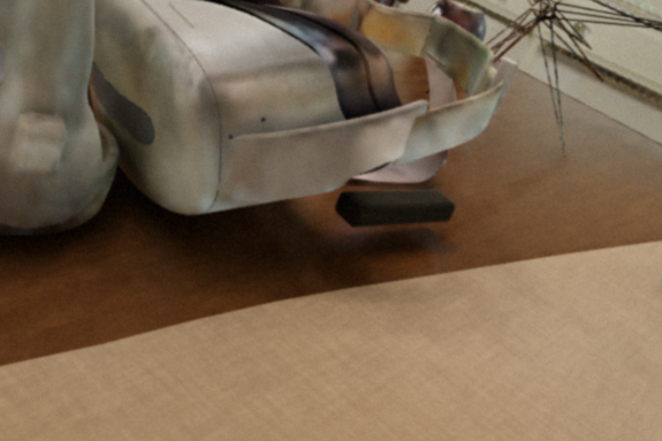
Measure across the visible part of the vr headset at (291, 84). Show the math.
Real span ~ 20.3 cm
Endpoints: (89, 86), (509, 83)
Apparent span = sqrt((509 - 89)**2 + (86 - 83)**2) = 420 px
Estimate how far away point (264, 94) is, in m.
0.338
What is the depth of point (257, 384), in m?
0.296
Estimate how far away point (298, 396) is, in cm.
29.8
